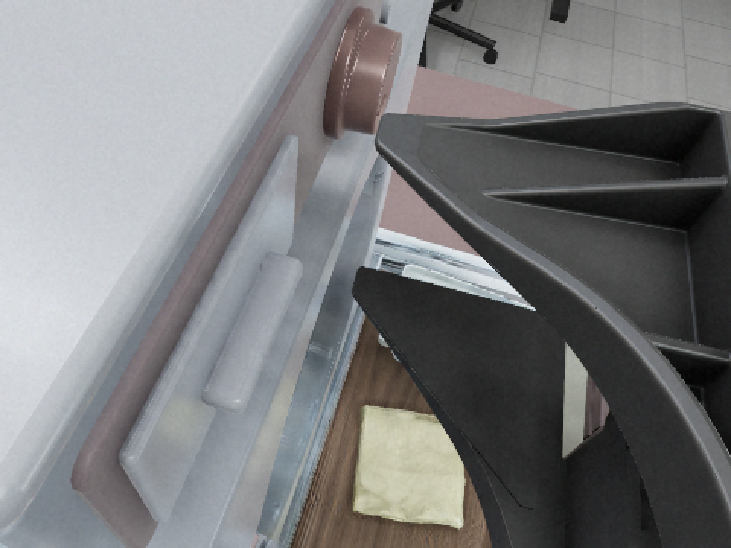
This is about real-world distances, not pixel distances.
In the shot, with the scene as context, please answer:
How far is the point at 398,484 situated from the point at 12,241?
0.506 metres

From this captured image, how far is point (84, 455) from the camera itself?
106 mm

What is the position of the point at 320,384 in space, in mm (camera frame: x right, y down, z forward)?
(-39, 95, 524)

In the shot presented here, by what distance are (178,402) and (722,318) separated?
11.2 cm

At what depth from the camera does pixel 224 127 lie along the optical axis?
131mm

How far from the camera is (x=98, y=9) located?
0.149 metres

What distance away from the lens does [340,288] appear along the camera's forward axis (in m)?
0.528

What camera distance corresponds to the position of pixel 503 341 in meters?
0.215

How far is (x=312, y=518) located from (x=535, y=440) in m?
0.397

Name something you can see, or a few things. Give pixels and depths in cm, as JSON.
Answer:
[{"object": "washing machine soap drawer", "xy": [229, 341], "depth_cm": 15.7}, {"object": "washing machine dial", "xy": [354, 86], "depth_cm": 21.5}, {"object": "yellow cloth", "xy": [393, 448], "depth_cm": 58.4}]

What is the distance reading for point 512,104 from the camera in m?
1.135

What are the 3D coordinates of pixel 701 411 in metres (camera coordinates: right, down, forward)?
(0.054, 0.022, 0.101)

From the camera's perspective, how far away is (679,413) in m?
0.102

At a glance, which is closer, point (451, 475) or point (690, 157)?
point (690, 157)

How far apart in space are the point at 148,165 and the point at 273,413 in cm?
12.0

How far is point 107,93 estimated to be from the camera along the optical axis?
13.2 centimetres

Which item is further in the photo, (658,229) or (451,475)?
(451,475)

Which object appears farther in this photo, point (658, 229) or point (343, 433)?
point (343, 433)
